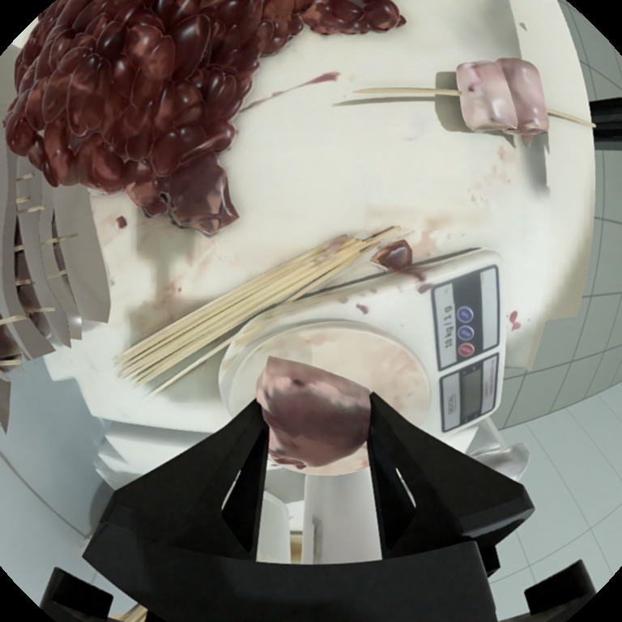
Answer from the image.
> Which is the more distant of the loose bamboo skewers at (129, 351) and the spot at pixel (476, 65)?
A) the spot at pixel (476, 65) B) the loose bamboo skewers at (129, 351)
B)
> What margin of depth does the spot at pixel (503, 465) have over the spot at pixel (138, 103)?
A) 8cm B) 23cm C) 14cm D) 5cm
C)
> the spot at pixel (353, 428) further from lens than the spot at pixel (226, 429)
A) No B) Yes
B)
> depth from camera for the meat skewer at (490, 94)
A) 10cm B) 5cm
A)
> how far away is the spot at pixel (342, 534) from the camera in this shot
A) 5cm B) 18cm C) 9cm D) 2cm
B)
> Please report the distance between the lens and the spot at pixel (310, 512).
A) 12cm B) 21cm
B)
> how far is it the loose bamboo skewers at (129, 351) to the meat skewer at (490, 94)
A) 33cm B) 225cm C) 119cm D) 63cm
A)
